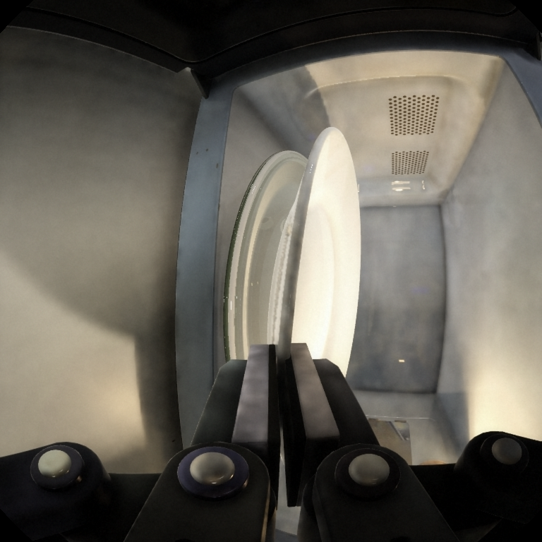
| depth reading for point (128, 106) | 4.2 inches |
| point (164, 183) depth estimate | 5.5 inches |
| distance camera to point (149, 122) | 4.8 inches |
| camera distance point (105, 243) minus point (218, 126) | -1.0 inches |
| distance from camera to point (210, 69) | 4.8 inches |
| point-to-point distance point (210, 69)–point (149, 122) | 2.1 inches |
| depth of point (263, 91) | 5.3 inches |
